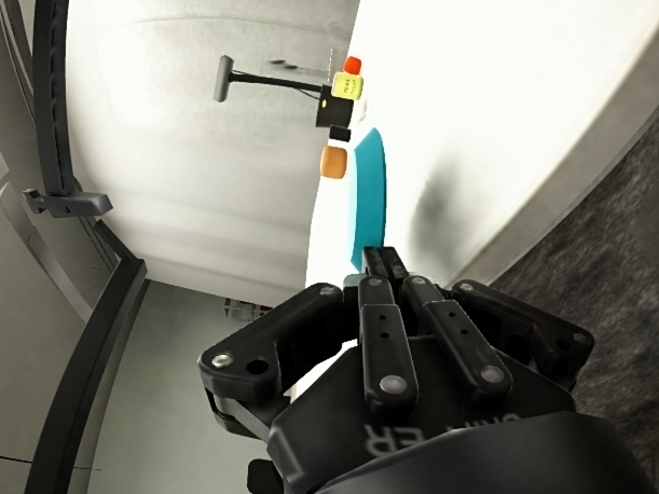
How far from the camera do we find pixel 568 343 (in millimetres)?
83

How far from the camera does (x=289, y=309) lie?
107mm

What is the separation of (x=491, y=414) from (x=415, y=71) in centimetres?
27.4

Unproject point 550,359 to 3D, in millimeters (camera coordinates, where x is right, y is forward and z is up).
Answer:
(67, 82, -33)

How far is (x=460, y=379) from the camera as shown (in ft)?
0.248

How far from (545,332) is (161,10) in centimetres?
200.4

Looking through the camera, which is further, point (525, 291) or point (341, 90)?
point (525, 291)

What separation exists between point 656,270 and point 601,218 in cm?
26.3

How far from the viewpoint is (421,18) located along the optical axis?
0.814 ft

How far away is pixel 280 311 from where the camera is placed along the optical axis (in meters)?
0.105

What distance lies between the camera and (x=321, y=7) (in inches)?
52.20

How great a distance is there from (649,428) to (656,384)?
11.3 centimetres

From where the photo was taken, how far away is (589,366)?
2.395ft

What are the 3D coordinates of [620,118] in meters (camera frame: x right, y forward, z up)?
(0.091, 0.071, 0.043)

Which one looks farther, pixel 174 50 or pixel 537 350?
pixel 174 50

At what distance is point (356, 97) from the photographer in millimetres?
559

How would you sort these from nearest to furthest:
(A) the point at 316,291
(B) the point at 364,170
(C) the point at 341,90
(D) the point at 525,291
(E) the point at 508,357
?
(E) the point at 508,357, (A) the point at 316,291, (B) the point at 364,170, (C) the point at 341,90, (D) the point at 525,291
